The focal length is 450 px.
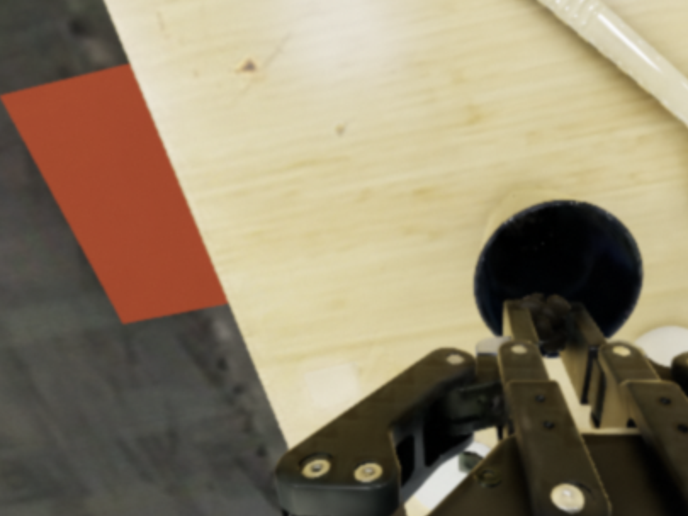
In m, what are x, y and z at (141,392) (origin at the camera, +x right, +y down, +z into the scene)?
(-0.567, 0.423, 1.550)

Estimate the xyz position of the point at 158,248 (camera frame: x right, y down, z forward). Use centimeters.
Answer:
(-44.9, -1.5, 137.1)

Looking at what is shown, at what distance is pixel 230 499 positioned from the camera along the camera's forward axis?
161.8 cm

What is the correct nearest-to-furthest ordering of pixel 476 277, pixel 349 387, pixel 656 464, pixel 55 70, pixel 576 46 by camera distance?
1. pixel 656 464
2. pixel 476 277
3. pixel 576 46
4. pixel 349 387
5. pixel 55 70

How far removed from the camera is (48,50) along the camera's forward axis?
1278 millimetres

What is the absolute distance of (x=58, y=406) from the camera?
1642mm

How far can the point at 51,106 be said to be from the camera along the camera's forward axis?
1319 millimetres

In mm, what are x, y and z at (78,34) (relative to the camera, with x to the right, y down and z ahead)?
(-550, -494, 1247)

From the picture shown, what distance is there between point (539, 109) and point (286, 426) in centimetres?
33.5

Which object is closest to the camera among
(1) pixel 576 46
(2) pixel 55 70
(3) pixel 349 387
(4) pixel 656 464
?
(4) pixel 656 464

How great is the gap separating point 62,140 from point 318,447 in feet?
4.717

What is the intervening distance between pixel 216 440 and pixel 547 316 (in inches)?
62.05

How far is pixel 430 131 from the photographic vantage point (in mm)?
305

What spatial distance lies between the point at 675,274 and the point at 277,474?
327mm

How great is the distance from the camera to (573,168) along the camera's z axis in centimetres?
28.4

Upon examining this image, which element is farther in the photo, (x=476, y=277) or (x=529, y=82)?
(x=529, y=82)

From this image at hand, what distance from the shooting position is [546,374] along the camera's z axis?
10.2 centimetres

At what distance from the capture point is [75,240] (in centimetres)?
142.9

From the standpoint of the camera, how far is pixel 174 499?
1673 millimetres

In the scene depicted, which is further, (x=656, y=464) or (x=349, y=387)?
(x=349, y=387)

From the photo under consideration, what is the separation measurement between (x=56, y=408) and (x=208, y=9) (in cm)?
165.0

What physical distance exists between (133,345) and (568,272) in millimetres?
1458

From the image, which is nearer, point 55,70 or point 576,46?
point 576,46
